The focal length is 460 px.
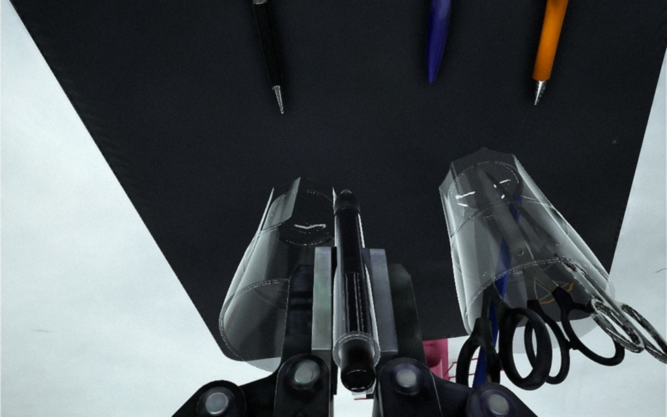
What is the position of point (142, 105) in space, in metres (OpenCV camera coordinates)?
(-0.124, -0.067, 0.298)

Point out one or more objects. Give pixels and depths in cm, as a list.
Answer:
- black scissors (544, 363): 20.2 cm
- purple pen (435, 20): 25.5 cm
- silver black pen (270, 40): 26.4 cm
- orange pen (554, 20): 25.5 cm
- steel scissors (604, 303): 22.0 cm

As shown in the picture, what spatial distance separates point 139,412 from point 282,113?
0.442 meters

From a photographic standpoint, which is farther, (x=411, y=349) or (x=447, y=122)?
(x=447, y=122)

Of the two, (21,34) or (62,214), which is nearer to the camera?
(21,34)

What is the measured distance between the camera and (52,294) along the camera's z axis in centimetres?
41.6

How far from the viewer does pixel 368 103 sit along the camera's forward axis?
0.298m

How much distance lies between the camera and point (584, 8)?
26.2cm

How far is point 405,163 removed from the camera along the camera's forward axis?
32.7 cm

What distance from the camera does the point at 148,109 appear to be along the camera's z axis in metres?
0.300

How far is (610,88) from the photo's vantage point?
0.960 feet

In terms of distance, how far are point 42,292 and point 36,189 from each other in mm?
122

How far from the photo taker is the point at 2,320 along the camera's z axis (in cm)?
43.8

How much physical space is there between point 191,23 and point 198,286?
0.229 m

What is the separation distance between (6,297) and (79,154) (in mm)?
193

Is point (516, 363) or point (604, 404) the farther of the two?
point (604, 404)

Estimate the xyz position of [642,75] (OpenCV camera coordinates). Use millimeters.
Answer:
(194, -84, 287)

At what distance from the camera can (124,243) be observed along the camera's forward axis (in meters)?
0.377
